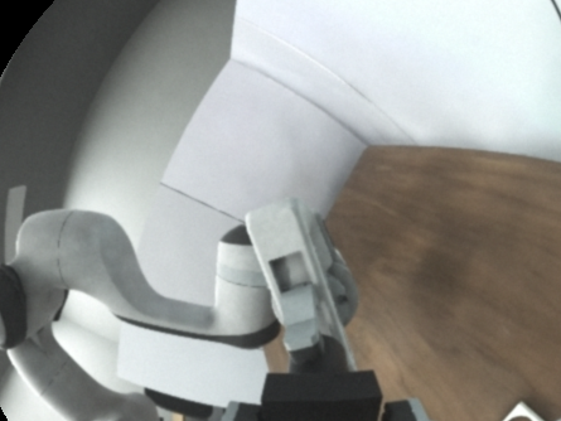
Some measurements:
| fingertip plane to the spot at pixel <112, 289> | 0.131 m |
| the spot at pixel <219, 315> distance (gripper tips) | 0.251 m |
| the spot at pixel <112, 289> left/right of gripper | left |
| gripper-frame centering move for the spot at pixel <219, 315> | 0.131 m left, then 0.058 m down |
